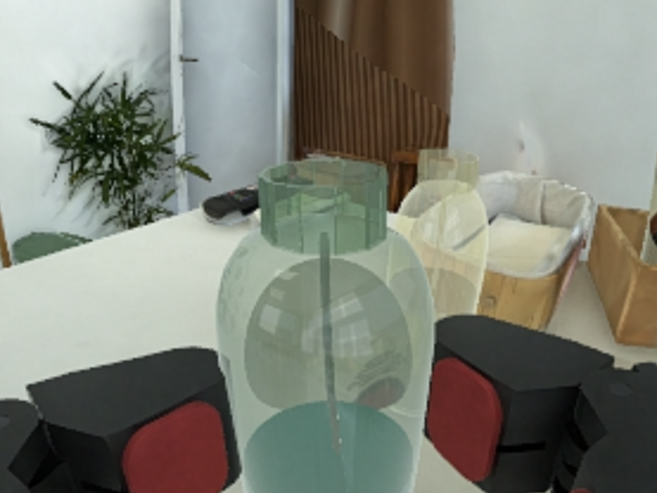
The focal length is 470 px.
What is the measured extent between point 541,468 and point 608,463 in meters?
0.043

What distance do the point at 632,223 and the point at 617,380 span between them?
0.403 m

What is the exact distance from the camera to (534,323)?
323 mm

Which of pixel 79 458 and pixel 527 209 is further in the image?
pixel 527 209

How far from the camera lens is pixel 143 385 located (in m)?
0.111

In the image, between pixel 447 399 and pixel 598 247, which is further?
pixel 598 247

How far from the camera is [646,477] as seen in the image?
0.066 m

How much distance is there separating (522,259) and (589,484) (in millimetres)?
344

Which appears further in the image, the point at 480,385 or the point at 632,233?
the point at 632,233

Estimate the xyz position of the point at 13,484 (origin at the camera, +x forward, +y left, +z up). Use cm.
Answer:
(6.7, 5.8, -4.8)

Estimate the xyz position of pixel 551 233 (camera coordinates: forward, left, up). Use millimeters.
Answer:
(449, -232, 8)

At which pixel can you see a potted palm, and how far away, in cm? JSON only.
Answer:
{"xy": [91, 131], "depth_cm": 166.2}

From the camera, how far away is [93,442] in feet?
0.293

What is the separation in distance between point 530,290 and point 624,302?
9.1cm

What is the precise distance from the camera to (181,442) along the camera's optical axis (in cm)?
10.4

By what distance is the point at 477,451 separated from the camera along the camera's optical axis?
0.379 ft

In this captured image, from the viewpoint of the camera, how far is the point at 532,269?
36.8 centimetres

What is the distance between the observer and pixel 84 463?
0.302 ft
